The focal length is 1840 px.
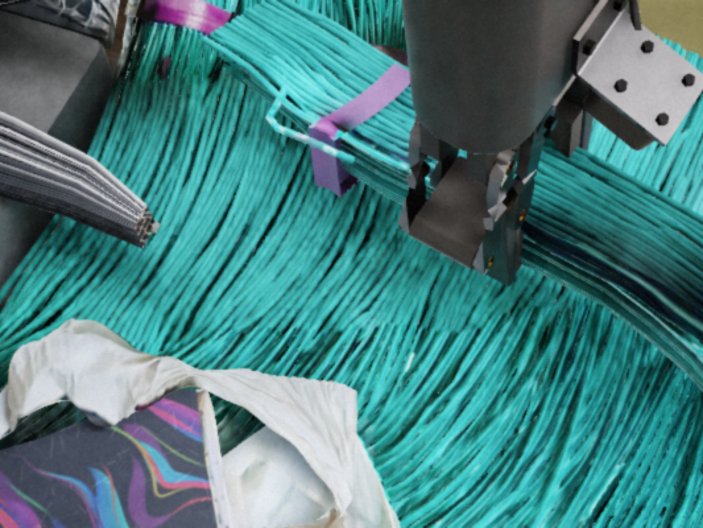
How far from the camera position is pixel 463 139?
53.9 cm

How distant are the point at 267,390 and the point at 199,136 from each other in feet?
0.431

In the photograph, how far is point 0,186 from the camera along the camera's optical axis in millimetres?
683

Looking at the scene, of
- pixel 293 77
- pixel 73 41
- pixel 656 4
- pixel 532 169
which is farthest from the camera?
pixel 656 4

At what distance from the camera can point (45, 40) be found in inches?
28.57

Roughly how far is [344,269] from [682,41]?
0.577 metres

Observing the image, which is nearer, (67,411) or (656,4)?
(67,411)

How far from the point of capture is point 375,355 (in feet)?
2.256

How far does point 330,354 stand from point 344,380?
0.012 meters

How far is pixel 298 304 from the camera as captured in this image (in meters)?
0.693

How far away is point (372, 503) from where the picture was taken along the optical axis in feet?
2.110

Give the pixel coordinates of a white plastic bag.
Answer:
(314,457)

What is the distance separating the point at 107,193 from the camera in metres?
0.672

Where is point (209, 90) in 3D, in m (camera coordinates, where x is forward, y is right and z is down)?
(0.748, -0.058, -0.071)

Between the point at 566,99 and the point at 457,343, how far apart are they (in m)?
0.107

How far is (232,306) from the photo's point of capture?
695 mm

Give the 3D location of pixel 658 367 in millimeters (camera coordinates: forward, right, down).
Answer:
(676, 113, 38)

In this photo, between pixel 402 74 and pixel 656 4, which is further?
pixel 656 4
